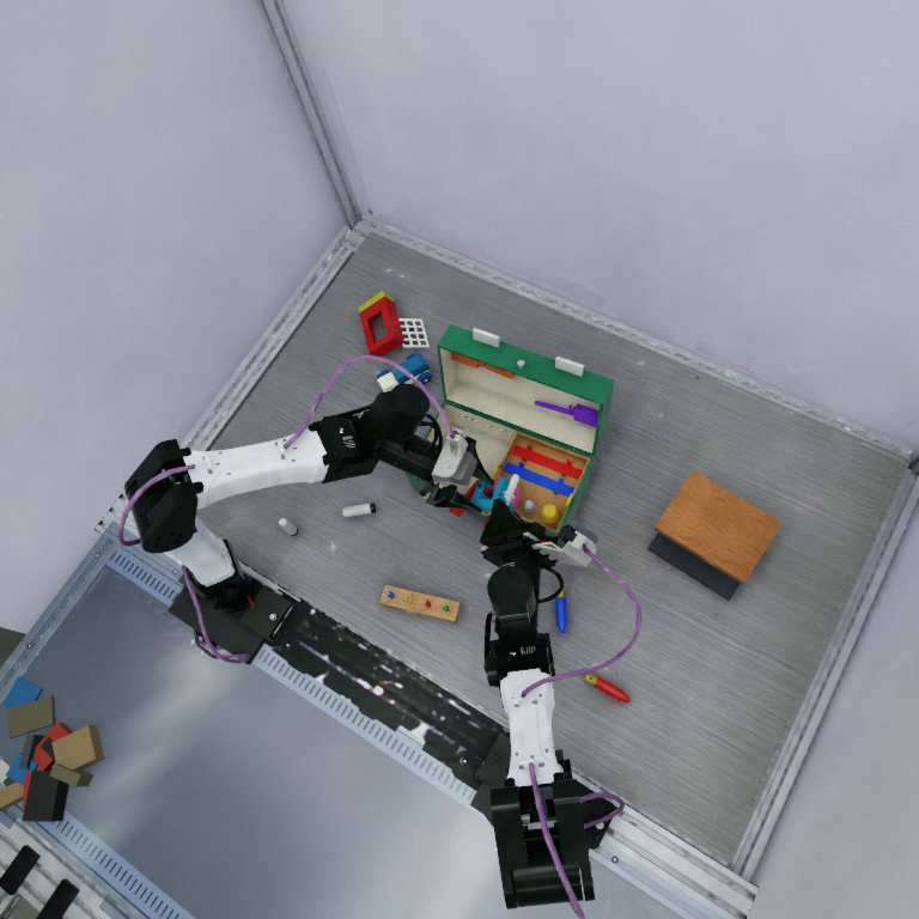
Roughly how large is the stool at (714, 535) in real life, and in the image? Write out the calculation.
True size: about 15.1 cm
Endpoints: (667, 506), (757, 563)
Size in the image = sqrt((757 - 667)^2 + (563 - 506)^2) = 107 px
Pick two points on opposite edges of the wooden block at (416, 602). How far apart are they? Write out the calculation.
True size: about 13.6 cm
Endpoints: (381, 594), (459, 613)
Size in the image = sqrt((459 - 381)^2 + (613 - 594)^2) = 80 px
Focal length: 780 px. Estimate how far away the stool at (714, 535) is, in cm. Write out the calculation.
Distance = focal length * true size / size in the image = 780 * 15.1 / 107 = 110.1 cm
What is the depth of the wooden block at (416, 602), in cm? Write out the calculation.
Distance = focal length * true size / size in the image = 780 * 13.6 / 80 = 132.6 cm
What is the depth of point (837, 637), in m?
1.242
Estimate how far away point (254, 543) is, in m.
1.403
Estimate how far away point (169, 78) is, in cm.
114.5
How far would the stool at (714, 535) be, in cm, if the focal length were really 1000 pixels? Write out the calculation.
Distance = focal length * true size / size in the image = 1000 * 15.1 / 107 = 141.1 cm
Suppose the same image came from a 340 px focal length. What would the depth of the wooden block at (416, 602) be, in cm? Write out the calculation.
Distance = focal length * true size / size in the image = 340 * 13.6 / 80 = 57.8 cm
